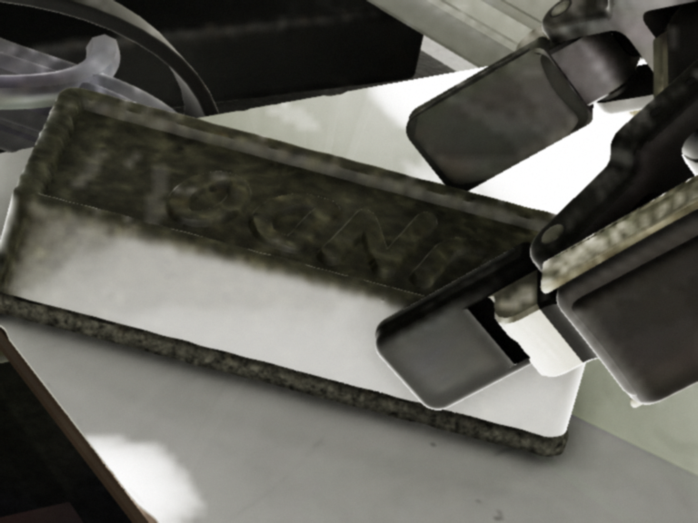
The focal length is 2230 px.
<question>what depth is the point at column 174, row 140 at
[centimetres]</question>
<answer>Estimated at 49.0 centimetres.</answer>
<question>Do you think the point at column 622, row 123 or the point at column 637, row 427 is closer to the camera?</question>
<answer>That would be the point at column 637, row 427.</answer>
<question>Which is at less depth: the point at column 234, row 61 or the point at column 614, row 22?</question>
<answer>Going with the point at column 614, row 22.</answer>
<question>What is the distance between the camera and the point at column 363, row 396 in centimetres?</question>
<answer>Maybe 47.0 centimetres.</answer>
<question>How far from the camera would you say the point at column 514, row 78 is in centimetres?</question>
<answer>Depth: 49.2 centimetres.</answer>
